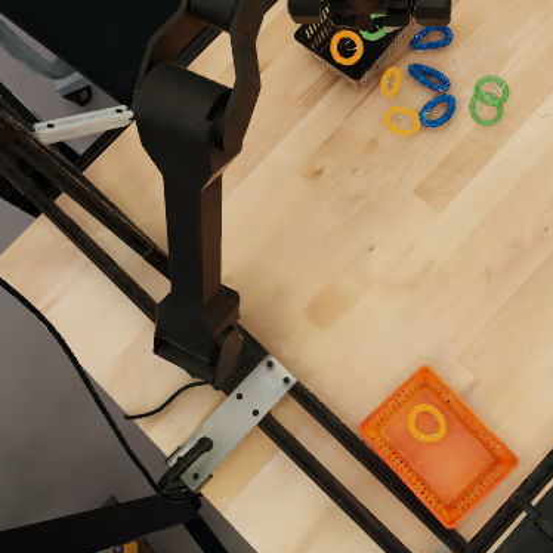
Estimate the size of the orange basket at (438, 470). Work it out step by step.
True span ≈ 15.6 cm
Edge pixels: (390, 396), (486, 496)
Span in pixels = √((486 - 390)² + (496 - 396)²) = 139 px
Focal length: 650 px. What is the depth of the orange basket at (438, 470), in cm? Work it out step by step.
Depth = focal length · true span / span in pixels = 650 · 15.6 / 139 = 72.9 cm
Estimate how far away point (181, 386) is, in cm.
85.3
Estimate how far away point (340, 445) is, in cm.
81.6
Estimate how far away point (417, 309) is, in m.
0.838
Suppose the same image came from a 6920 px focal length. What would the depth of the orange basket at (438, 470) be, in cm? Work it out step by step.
Depth = focal length · true span / span in pixels = 6920 · 15.6 / 139 = 776.6 cm
